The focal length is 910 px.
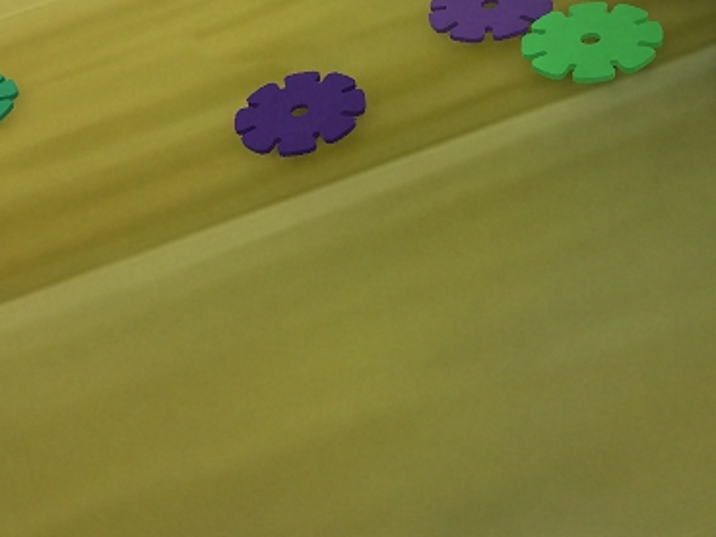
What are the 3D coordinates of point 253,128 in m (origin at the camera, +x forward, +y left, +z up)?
(0.221, 0.025, 0.034)

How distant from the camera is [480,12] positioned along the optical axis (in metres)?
0.237

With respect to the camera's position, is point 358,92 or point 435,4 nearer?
point 358,92

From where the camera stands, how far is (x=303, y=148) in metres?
0.210

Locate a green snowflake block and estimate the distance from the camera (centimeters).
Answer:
(559, 49), 21.8 centimeters

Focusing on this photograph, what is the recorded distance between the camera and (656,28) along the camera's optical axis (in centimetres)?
21.7

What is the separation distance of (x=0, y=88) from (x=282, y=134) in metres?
0.095

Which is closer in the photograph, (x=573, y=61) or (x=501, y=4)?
(x=573, y=61)

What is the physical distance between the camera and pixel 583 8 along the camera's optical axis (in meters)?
0.229

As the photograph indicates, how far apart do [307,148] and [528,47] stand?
60 millimetres

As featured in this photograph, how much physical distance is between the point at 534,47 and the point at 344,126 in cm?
5.1

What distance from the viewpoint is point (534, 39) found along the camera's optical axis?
0.731 feet

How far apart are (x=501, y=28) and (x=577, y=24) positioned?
1.8cm

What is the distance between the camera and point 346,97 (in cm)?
22.1

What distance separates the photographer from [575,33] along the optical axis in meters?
0.222

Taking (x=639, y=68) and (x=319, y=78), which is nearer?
(x=639, y=68)

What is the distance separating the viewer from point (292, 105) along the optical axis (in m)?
0.223

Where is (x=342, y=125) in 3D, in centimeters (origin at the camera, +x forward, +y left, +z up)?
(21.3, 0.4, 3.4)
